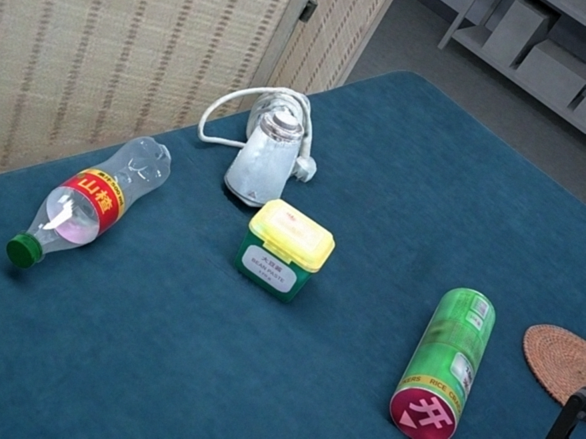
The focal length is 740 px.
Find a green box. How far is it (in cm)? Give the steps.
Pixel: (271, 280)
Edge pixels: (240, 247), (300, 288)
Size in pixels = sqrt((300 - 240)**2 + (288 - 247)**2) = 73 px
True size ~ 7.7 cm
Distance = focal length * true size / size in pixels = 740 * 7.7 / 73 = 78.1 cm
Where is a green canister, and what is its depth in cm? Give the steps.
Pixel: (433, 374)
Edge pixels: (414, 353), (475, 376)
Size in pixels = sqrt((475 - 414)**2 + (376 - 353)**2) = 65 px
True size ~ 6.5 cm
Distance = focal length * true size / size in pixels = 740 * 6.5 / 65 = 74.0 cm
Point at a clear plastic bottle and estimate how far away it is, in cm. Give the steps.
Pixel: (61, 222)
Edge pixels: (78, 174), (114, 222)
Size in pixels = sqrt((114 - 78)**2 + (222 - 174)**2) = 60 px
True size ~ 6.1 cm
Distance = focal length * true size / size in pixels = 740 * 6.1 / 60 = 75.2 cm
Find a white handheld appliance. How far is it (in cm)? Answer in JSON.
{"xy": [257, 183], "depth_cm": 88.3}
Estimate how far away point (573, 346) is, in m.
0.963
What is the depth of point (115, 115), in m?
1.223
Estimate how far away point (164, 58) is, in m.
1.172
